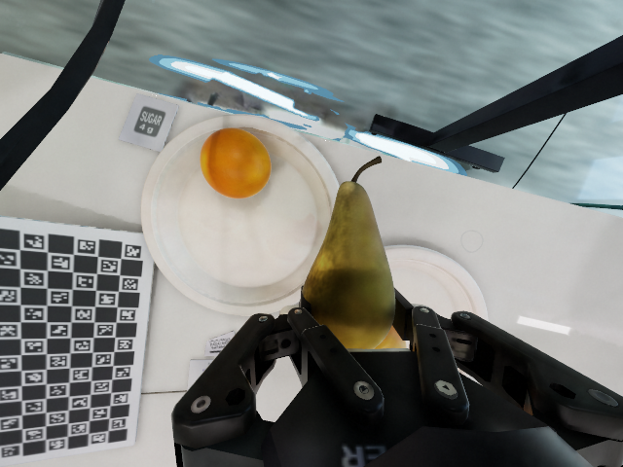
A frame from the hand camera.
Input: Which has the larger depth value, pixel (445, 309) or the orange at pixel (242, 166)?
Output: pixel (445, 309)
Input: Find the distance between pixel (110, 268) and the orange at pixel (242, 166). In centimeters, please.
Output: 19.2 centimeters
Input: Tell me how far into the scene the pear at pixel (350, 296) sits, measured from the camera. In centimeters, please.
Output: 12.0 centimeters
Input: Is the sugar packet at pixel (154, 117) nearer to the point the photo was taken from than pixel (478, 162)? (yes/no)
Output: yes
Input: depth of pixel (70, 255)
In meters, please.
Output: 0.219 meters
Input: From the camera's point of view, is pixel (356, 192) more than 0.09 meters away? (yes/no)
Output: yes
